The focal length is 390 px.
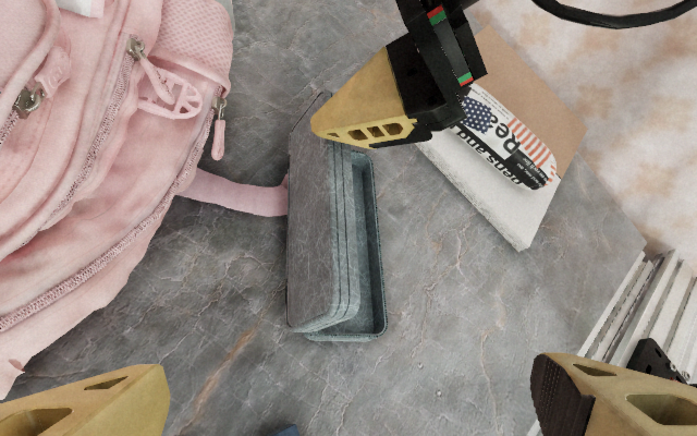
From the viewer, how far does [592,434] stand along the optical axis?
0.228 ft

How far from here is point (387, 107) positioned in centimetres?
20.9

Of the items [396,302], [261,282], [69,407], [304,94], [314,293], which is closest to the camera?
[69,407]

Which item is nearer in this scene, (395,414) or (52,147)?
(52,147)

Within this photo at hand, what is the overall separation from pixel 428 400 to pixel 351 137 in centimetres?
20.3

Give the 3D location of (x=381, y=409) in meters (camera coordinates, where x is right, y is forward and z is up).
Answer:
(0.023, 0.274, -0.134)

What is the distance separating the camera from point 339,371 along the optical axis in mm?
272

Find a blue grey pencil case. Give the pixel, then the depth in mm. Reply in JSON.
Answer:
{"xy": [338, 262], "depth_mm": 214}

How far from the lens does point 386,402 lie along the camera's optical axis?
0.278 metres

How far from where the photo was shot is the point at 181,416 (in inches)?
8.67

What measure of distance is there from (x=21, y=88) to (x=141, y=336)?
13.9 centimetres

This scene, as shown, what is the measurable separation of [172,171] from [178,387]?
124 millimetres

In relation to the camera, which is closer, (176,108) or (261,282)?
(176,108)

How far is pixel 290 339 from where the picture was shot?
0.872 feet

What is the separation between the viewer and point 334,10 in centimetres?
44.4

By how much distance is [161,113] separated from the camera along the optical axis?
23.6 cm

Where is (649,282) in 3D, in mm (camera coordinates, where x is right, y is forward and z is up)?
(423, 550, -91)

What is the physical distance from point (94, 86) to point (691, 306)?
705 millimetres
